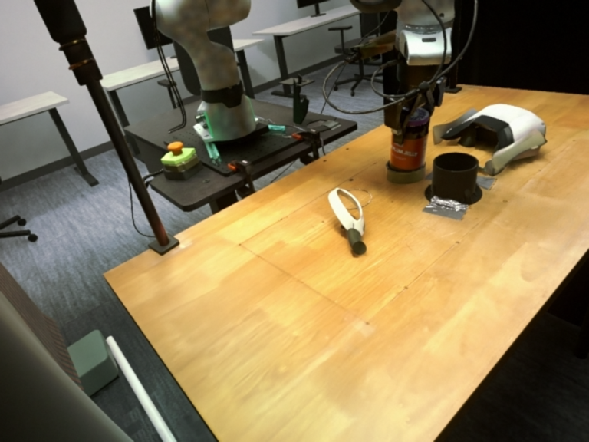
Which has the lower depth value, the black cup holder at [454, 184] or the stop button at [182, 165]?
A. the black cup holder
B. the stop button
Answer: A.
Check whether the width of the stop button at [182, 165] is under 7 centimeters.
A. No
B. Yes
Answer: A.
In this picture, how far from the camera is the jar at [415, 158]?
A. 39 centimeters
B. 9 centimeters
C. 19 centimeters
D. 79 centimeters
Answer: D.
